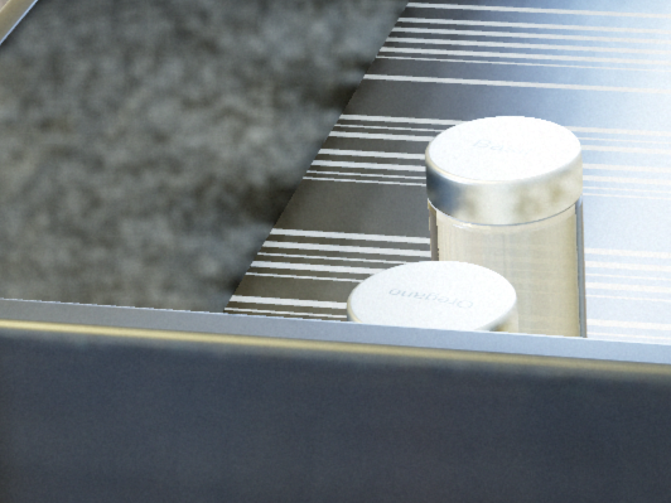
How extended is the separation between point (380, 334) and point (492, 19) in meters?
0.525

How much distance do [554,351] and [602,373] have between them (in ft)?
0.042

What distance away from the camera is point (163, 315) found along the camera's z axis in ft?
2.471

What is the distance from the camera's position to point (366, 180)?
113.4cm

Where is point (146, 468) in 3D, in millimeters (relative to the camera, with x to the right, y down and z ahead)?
(-43, 49, 762)

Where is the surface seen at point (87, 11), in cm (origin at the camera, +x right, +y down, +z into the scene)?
(-6.8, -6.5, 91.4)

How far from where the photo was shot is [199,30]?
3.330 ft

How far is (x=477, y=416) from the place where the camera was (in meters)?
0.733

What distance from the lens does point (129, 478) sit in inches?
30.11

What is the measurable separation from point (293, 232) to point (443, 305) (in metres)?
0.252

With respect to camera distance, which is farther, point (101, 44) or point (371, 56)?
point (371, 56)

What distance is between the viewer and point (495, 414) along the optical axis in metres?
0.732

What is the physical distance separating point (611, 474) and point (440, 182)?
0.210 meters

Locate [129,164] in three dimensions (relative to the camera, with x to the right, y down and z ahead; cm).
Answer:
(-5.9, -2.5, 95.7)

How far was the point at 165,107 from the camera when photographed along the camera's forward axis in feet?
3.238

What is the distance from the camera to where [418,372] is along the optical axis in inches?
28.81

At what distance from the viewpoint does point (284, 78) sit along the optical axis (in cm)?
110.9

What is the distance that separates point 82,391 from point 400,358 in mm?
76

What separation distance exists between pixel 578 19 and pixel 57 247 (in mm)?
391
